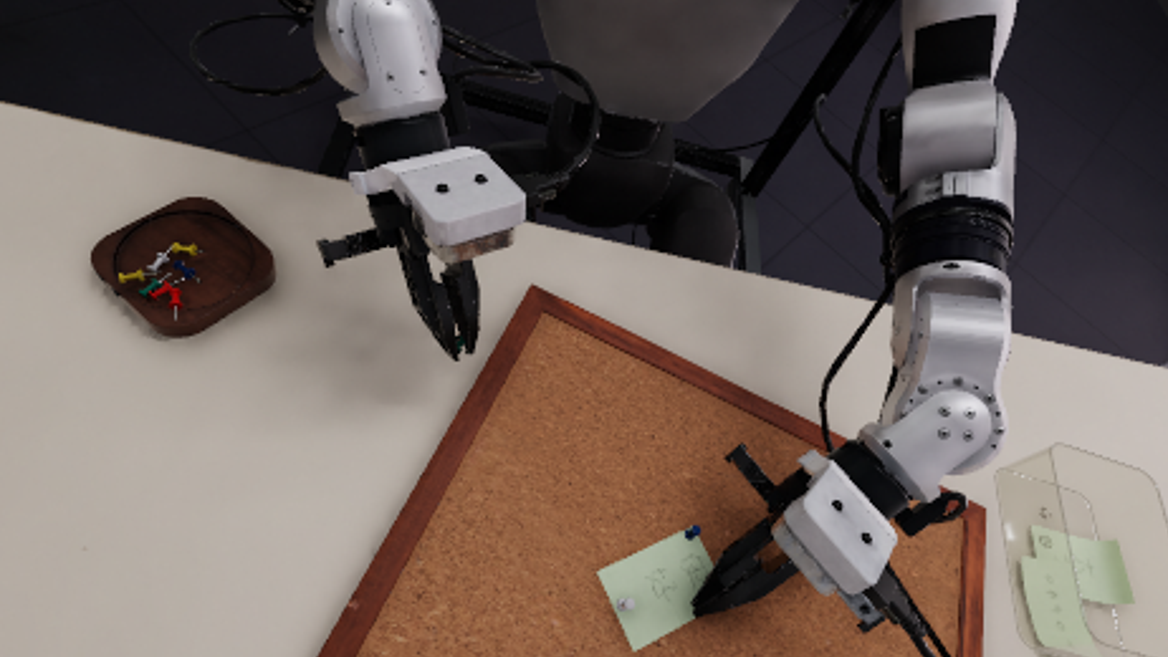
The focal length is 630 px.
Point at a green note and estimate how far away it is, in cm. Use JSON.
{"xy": [673, 569], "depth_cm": 41.1}
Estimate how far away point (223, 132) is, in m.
1.445
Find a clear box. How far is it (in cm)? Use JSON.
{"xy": [1108, 488], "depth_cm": 52.9}
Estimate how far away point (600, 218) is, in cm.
69.0
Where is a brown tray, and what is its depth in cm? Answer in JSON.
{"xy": [135, 246], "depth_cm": 42.6}
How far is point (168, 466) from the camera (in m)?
0.378
